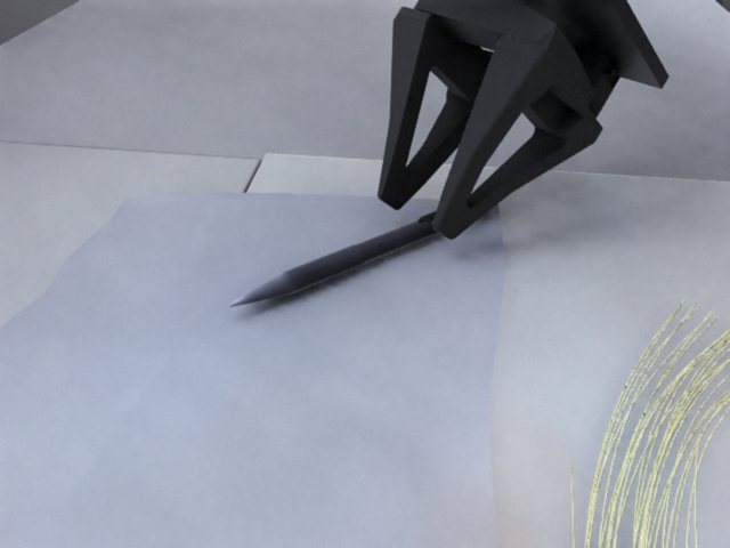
(1) Compute the depth of the spot at (x=118, y=95) in camera coordinates. Roughly is fine. Say it as you would aloud.
Solution: Fifty centimetres.
(2) Relative to the camera, is the dark pen at (x=365, y=251) farther off than the yellow strands at (x=671, y=430)? Reply YES or NO.
Solution: YES.
(3) camera to the spot at (x=494, y=143) distance pls
Roughly is fine. Say it as you would aloud.
Solution: Thirty centimetres.
